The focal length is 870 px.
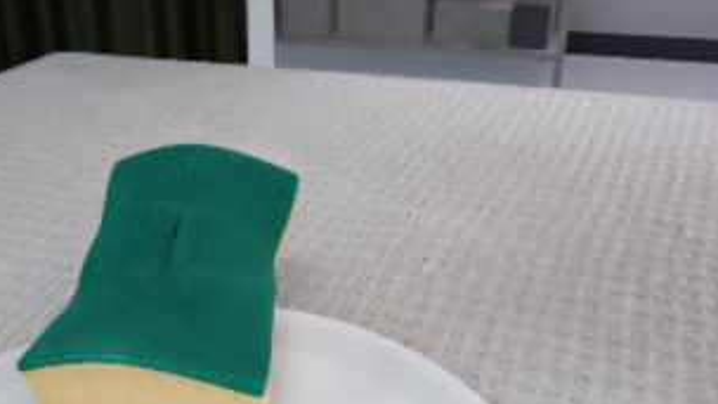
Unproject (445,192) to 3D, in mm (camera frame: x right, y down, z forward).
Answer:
(38, -4, 388)

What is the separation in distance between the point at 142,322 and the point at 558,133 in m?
0.30

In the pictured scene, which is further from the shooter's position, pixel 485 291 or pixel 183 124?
pixel 183 124

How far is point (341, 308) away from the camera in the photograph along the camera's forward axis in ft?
0.96

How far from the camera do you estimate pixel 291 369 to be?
0.25 m

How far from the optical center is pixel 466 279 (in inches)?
12.29

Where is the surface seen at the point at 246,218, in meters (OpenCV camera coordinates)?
(-0.035, 0.005, 0.265)

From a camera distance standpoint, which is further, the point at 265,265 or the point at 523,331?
the point at 523,331

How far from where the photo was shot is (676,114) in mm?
495

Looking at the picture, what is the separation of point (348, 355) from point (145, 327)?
0.06 metres

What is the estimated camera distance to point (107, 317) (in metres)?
0.22

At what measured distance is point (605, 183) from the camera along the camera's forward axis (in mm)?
402

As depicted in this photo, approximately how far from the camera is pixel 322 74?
1.841 ft

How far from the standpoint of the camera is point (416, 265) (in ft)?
1.05

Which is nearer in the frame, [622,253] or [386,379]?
[386,379]

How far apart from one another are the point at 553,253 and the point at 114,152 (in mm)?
220

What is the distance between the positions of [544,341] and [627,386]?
30mm
